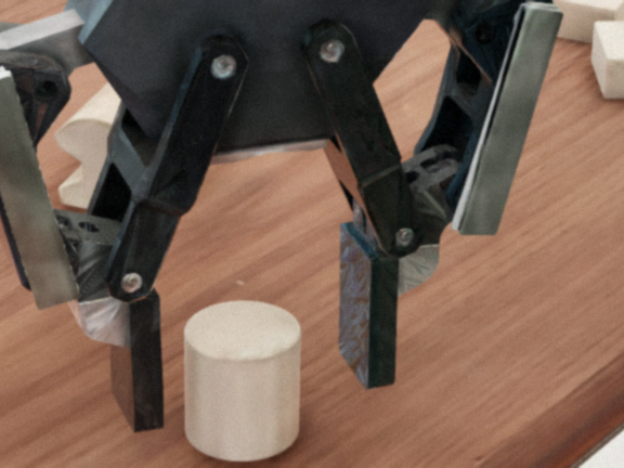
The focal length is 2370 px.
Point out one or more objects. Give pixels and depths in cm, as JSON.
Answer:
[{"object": "short cylinder block", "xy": [234, 365], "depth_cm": 57.0}]

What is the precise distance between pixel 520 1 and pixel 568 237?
155 millimetres

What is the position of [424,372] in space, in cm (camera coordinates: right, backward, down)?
(2.9, -62.2, 3.6)

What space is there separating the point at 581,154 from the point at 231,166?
109mm

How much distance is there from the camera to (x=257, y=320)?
0.59 meters

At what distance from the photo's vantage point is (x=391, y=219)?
0.56 metres

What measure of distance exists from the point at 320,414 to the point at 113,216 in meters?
0.08

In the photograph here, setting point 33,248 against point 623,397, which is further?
point 623,397

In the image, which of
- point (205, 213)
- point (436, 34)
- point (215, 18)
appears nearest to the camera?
point (215, 18)

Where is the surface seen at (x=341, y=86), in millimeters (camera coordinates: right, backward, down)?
(7, -534, -33)

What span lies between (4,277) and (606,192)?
18.3cm

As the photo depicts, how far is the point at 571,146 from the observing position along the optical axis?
0.74m

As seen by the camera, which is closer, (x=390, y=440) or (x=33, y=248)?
(x=33, y=248)

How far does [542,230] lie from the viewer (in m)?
0.69

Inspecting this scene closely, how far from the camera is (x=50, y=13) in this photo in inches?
32.48

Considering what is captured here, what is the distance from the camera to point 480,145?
55.7 cm

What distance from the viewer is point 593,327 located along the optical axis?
0.64 m

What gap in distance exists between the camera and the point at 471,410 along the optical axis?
23.89 inches
